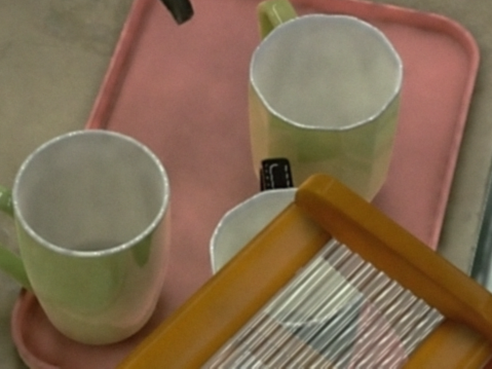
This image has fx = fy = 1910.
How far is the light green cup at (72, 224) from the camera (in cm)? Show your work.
Real size ~ 11.6 cm
Opposite edges: (72, 131), (72, 339)
Size in the image = 339 - 131 = 208 px
Depth = focal length * real size / size in the image = 1910 * 11.6 / 208 = 106.5 cm
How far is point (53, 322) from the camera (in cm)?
104.9
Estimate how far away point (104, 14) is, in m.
1.221
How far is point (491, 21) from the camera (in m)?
1.227
